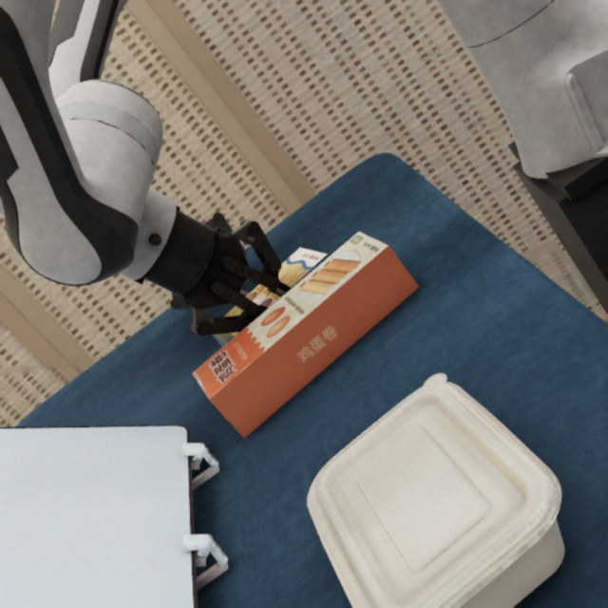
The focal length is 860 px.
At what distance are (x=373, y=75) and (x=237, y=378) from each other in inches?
36.14

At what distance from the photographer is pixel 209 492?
773 mm

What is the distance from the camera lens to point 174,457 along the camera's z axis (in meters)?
0.78

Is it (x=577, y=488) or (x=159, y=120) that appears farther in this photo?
(x=159, y=120)

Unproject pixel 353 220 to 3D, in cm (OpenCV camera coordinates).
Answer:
(6.3, -10.5, 109.0)

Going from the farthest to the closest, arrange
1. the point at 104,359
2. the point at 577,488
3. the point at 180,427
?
the point at 104,359
the point at 180,427
the point at 577,488

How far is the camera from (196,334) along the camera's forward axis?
1.13 m

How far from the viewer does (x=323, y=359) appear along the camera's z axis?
2.673ft

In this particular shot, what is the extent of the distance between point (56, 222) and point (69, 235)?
0.045 ft

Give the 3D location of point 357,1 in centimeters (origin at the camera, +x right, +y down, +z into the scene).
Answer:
(9.3, -52.6, 149.7)

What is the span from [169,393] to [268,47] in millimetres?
765

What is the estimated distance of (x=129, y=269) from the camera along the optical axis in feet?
2.67

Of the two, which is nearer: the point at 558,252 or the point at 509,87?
the point at 509,87

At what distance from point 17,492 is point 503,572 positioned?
1.434ft

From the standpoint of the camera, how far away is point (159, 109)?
60.82 inches

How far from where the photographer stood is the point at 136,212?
0.69m

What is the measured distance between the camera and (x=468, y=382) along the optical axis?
0.65 meters
